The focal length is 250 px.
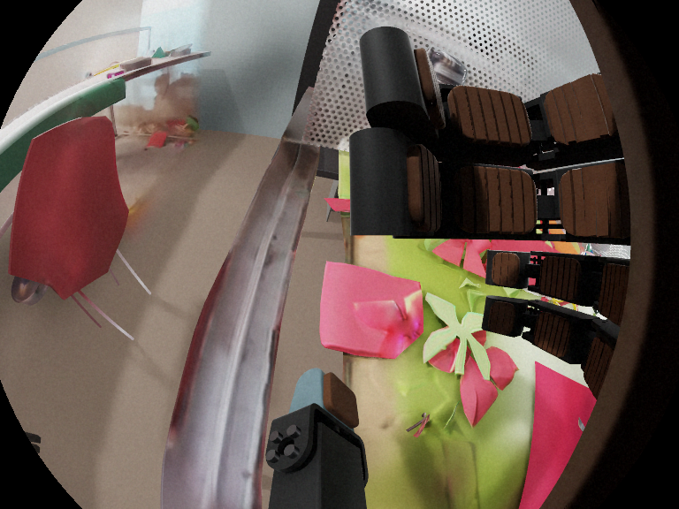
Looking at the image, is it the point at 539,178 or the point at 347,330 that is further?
the point at 347,330

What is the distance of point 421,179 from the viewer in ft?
0.139

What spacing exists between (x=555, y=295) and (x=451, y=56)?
0.349 metres

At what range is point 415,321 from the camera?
0.224 metres

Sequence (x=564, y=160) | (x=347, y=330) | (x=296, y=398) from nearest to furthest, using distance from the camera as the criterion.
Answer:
(x=564, y=160) → (x=296, y=398) → (x=347, y=330)

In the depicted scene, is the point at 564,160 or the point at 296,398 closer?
the point at 564,160

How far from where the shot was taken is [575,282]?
6.9cm

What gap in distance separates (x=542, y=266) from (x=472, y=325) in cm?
16.2

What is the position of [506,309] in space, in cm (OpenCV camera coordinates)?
(9.0, 3.0, 11.1)

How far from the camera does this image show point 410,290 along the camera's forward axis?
25.0cm

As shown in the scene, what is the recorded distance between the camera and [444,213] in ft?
0.203

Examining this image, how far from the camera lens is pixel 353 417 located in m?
0.076

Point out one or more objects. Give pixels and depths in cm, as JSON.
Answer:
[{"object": "folded red paper", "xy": [350, 315], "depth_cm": 21.3}]

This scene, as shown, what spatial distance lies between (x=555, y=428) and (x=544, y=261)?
272mm

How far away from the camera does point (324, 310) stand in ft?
0.690

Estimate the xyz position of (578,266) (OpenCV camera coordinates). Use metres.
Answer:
(0.097, 0.005, 0.068)

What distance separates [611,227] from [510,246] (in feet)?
1.102

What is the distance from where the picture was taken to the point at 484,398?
183mm
